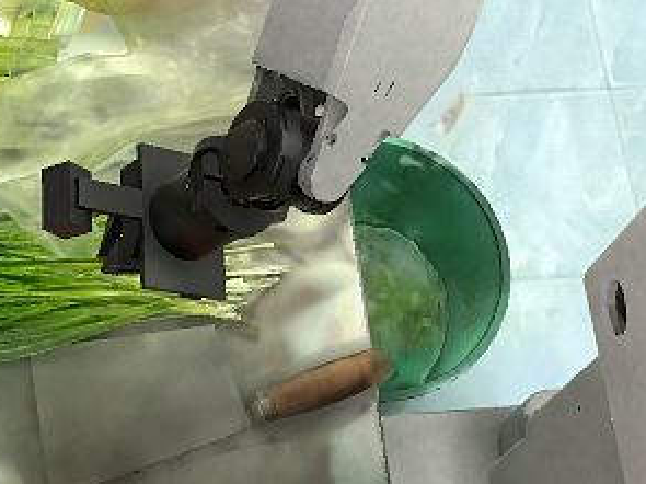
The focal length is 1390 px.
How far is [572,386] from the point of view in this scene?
913 millimetres

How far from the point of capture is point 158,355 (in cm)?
110.1

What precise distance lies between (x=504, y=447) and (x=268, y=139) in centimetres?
95.4

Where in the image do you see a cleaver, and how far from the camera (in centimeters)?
[128,399], 108.5 centimeters

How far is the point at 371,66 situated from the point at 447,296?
3.727 feet

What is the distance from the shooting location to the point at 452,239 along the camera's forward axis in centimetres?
184.8

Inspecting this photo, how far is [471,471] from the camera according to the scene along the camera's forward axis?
5.598 ft

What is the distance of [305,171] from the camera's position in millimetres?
815

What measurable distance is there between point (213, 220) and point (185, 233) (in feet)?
0.112

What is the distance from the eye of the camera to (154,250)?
0.916 m

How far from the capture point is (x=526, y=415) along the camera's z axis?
5.305 feet

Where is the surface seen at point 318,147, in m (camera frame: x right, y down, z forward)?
(-0.003, -0.055, 0.809)

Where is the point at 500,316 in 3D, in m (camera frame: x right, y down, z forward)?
(0.211, 0.088, 1.687)

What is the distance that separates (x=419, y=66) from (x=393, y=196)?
1.041 meters

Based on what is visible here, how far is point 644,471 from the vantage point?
0.639 metres
